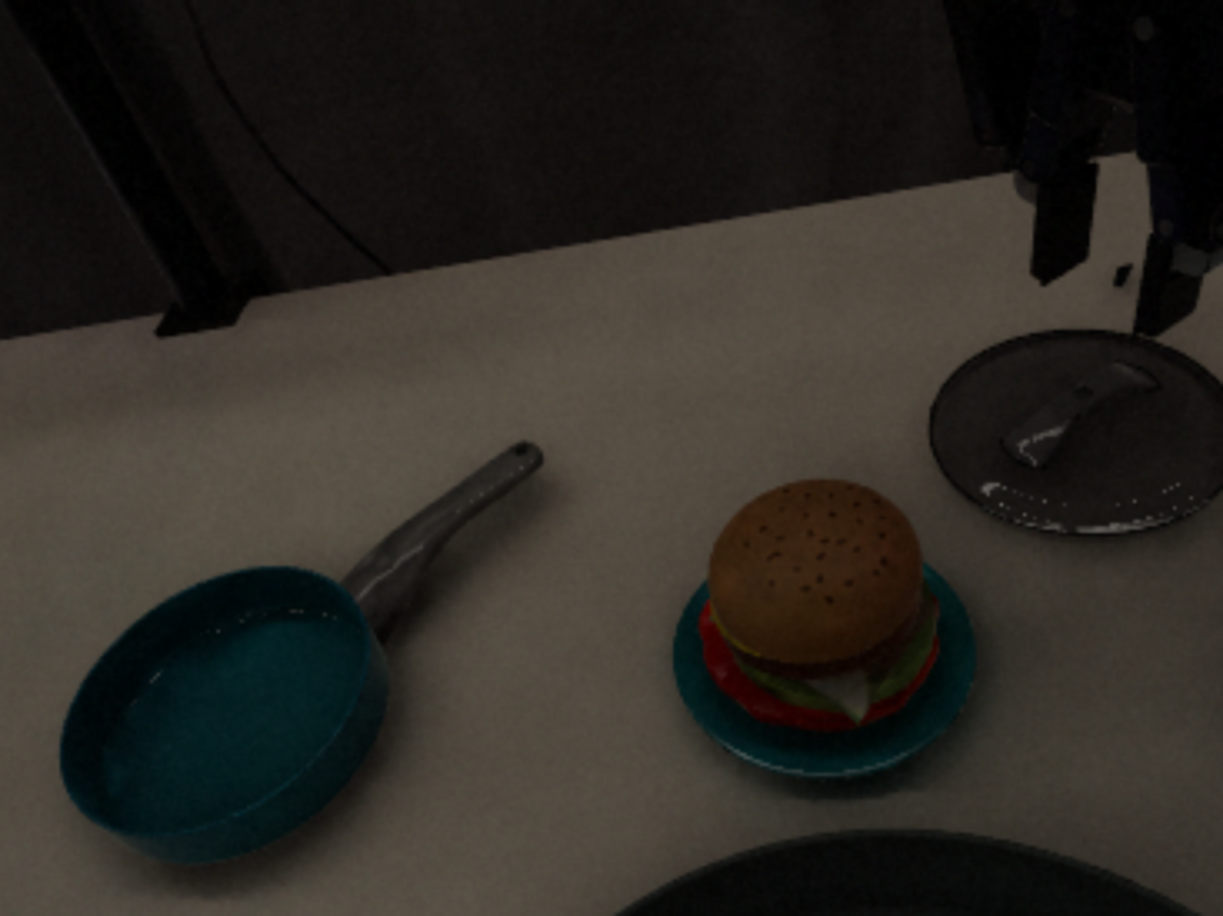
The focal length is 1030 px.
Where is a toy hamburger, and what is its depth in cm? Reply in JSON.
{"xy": [821, 581], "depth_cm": 29.7}
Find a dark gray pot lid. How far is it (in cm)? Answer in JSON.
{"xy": [1044, 404], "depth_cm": 39.5}
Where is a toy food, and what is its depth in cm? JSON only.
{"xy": [898, 671], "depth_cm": 31.5}
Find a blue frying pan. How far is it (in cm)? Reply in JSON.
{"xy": [164, 764], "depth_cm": 37.9}
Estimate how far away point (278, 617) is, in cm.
41.9
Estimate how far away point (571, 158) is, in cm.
110.0
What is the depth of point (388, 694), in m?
0.380
